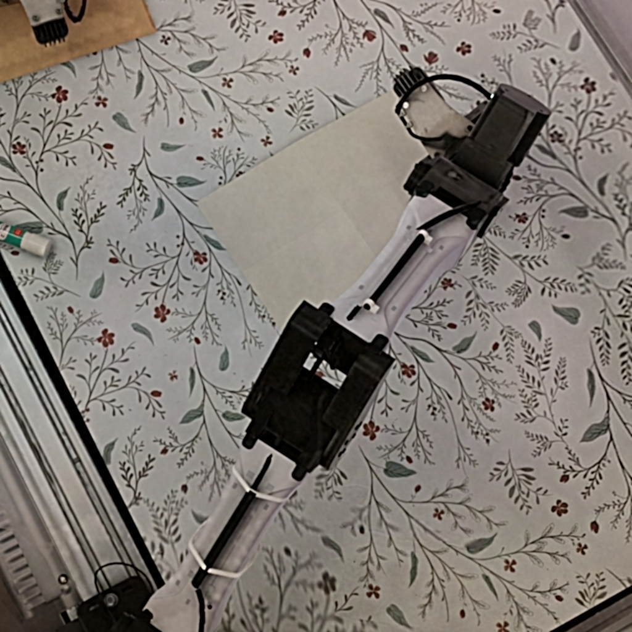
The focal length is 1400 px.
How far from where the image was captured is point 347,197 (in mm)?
1512

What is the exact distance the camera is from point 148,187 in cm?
151.4

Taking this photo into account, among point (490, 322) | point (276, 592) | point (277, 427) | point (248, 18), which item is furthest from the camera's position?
point (248, 18)

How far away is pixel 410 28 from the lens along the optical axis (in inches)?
62.58

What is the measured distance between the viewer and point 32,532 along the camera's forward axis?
139.0cm

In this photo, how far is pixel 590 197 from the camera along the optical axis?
5.036 feet

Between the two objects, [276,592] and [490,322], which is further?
[490,322]

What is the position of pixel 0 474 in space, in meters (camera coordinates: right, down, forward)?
(-0.318, 0.159, 1.406)

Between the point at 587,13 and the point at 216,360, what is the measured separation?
23.98 inches

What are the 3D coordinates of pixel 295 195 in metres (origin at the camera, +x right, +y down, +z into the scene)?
(-0.022, -0.131, 1.511)

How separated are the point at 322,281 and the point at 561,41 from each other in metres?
0.40

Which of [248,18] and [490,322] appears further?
[248,18]

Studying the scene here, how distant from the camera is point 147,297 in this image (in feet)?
4.84

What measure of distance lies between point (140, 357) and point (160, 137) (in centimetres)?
25.1

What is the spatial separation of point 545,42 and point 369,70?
20.6cm

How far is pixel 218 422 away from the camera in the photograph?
4.715 ft

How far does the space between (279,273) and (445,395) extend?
0.717 ft

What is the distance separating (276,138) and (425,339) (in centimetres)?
27.9

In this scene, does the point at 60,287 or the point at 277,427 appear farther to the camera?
the point at 60,287

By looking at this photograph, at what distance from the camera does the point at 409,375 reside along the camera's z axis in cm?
146.2

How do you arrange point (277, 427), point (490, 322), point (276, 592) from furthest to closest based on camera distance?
point (490, 322), point (276, 592), point (277, 427)

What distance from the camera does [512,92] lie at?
131.3 cm

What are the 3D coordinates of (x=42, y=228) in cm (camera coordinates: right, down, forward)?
(-29.2, -9.4, 149.4)
